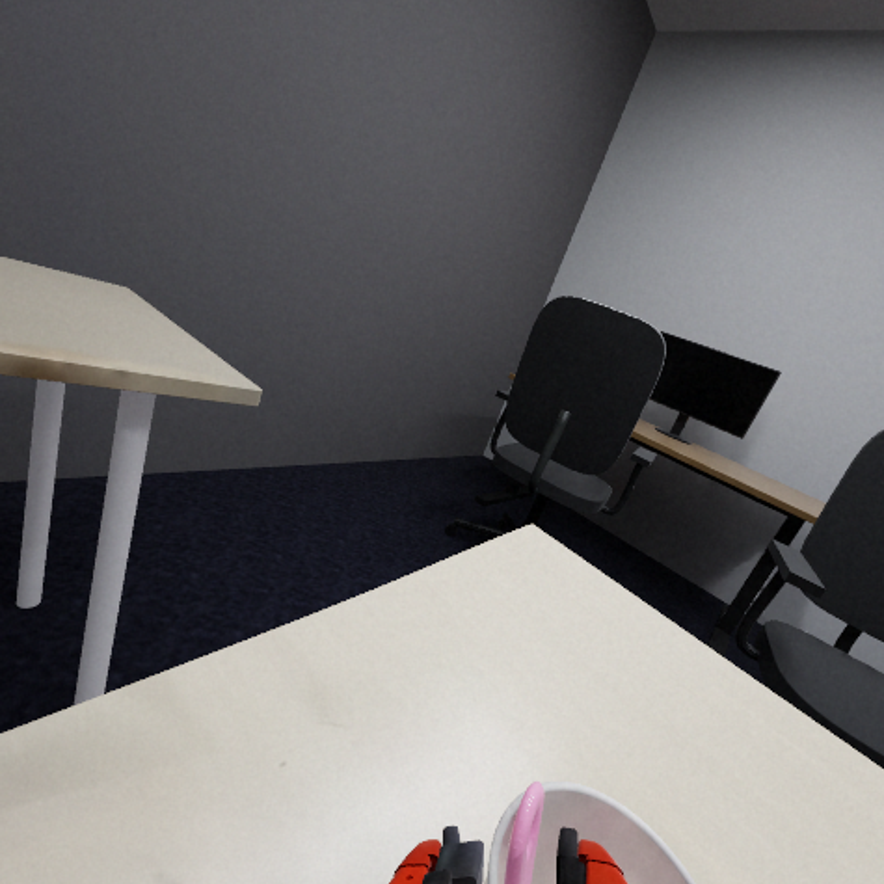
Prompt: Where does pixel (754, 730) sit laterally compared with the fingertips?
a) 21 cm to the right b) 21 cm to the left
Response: a

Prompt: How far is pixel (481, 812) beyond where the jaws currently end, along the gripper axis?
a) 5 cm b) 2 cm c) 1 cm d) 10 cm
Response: d

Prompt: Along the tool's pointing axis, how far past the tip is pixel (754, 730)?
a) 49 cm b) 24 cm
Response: b

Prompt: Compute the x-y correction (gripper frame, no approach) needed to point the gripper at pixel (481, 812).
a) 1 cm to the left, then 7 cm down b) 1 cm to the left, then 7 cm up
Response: a

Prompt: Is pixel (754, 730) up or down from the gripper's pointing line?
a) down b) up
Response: a

